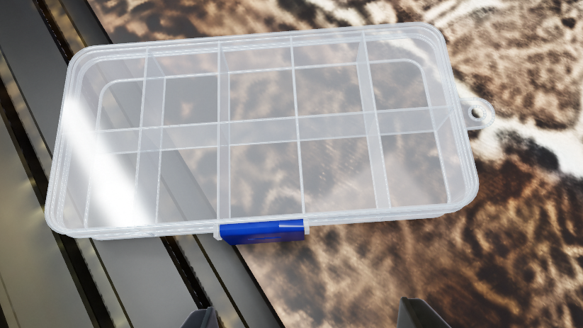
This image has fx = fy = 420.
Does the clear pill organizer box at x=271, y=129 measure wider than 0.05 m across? Yes.
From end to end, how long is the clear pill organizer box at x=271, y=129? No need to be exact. Approximately 0.14 m.
